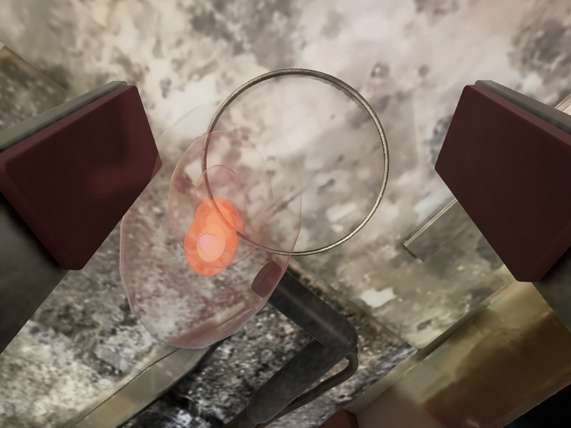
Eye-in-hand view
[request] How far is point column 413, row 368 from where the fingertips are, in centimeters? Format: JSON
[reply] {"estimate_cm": 44.7}
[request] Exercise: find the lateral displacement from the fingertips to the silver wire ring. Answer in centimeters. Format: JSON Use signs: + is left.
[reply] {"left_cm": -1.5}
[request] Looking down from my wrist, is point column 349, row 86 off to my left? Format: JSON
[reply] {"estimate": false}
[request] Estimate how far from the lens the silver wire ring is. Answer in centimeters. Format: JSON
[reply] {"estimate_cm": 8.3}
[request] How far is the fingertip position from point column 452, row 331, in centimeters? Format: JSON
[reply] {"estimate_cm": 41.8}
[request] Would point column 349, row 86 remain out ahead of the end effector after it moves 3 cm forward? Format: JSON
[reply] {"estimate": false}
